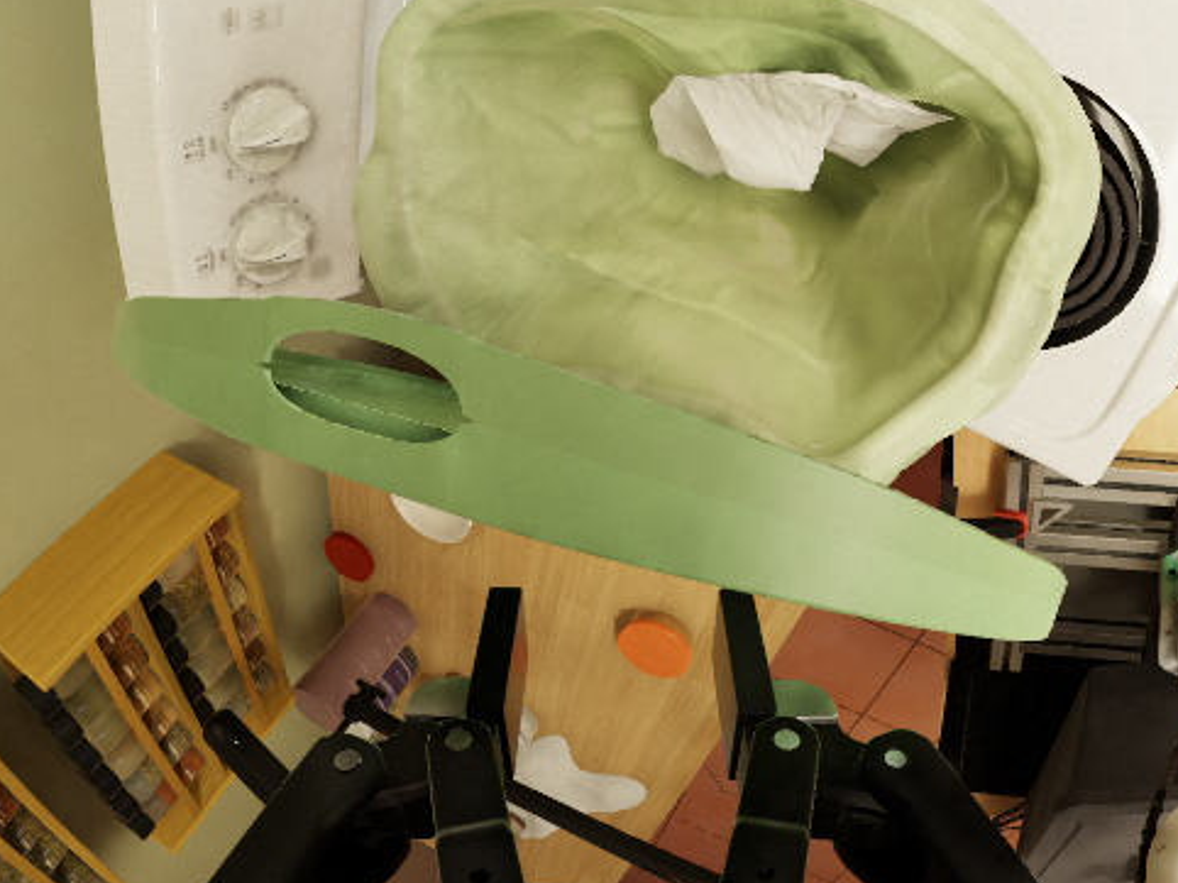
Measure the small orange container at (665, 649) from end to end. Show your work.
Actual size ≈ 7.5 cm
Endpoints: (623, 626), (691, 660)
Size in pixels = √((691 − 623)² + (660 − 626)²) = 76 px
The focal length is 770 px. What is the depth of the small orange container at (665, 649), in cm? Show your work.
Distance from the camera = focal length × actual size / size in pixels = 770 × 7.5 / 76 = 76.0 cm
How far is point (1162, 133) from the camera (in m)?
0.324
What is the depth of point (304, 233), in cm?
40.7
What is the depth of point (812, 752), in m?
0.121
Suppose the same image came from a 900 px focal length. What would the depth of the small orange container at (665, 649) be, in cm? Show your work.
Distance from the camera = focal length × actual size / size in pixels = 900 × 7.5 / 76 = 88.8 cm
